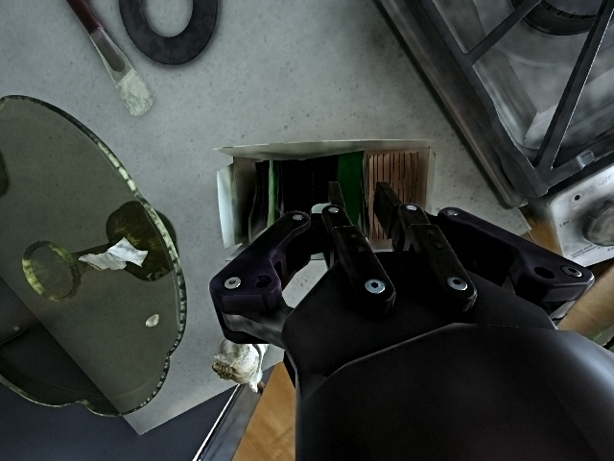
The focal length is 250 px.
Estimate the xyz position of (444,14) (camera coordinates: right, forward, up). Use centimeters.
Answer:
(13.6, 24.1, 21.2)

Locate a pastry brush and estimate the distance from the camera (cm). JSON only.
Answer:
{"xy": [125, 82], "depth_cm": 29.7}

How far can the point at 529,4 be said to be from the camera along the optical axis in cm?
17.6

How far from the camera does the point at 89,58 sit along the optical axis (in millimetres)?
309

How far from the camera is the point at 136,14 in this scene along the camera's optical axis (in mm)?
280

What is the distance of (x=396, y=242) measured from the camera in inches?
5.25

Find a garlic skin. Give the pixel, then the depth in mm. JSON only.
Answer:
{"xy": [107, 259], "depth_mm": 222}

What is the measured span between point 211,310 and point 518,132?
0.429 meters

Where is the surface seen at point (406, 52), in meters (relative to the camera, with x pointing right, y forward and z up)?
(0.096, 0.237, 0.171)

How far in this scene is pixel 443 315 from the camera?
0.073 meters

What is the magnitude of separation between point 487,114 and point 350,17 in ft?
0.522

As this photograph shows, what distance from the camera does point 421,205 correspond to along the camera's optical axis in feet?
0.578

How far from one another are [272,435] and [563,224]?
1.976m

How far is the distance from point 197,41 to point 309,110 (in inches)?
5.52

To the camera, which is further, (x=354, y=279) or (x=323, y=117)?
(x=323, y=117)

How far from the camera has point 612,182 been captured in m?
0.202

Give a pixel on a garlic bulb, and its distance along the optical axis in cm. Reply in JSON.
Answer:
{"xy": [245, 363], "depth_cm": 28.2}

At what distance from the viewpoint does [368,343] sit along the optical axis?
0.221 feet

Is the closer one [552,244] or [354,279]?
[354,279]

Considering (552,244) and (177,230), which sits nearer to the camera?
(552,244)
